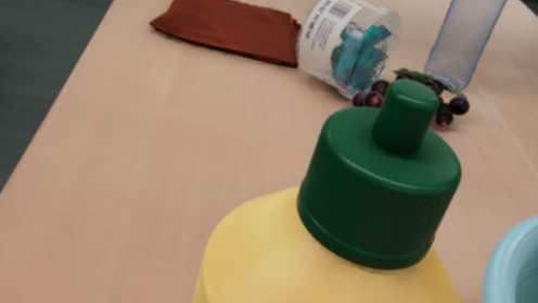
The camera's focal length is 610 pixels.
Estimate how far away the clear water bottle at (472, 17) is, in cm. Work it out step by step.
Actual size ≈ 5.4 cm
Endpoints: (449, 7), (493, 27)
Apparent size = √((493 - 449)² + (27 - 7)²) = 48 px
Distance = focal length × actual size / apparent size = 610 × 5.4 / 48 = 68.6 cm
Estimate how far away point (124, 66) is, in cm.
57.3
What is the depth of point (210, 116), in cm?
53.7
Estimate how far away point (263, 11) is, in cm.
76.7
